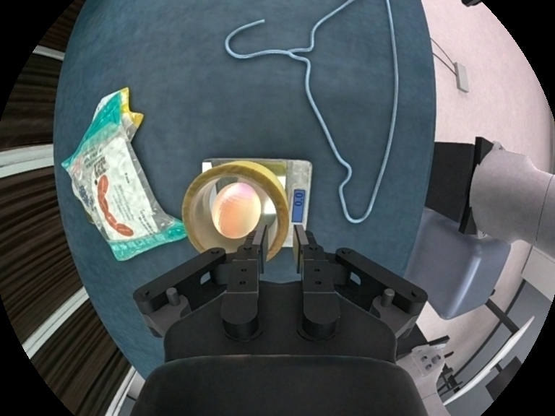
<question>Could you tell me how far apart the plastic food bag at (131, 127) and pixel (155, 217) really are?</question>
<answer>~13.0 cm</answer>
<question>How far away from the viewer does the plastic food bag at (131, 127) sit?</question>
<answer>~20.8 cm</answer>
<question>How far does pixel (298, 253) lie from the point of view of this shot?</question>
<answer>~12.2 cm</answer>
<question>Say the depth of the light blue clothes hanger at (326, 17).</question>
<answer>~16.6 cm</answer>
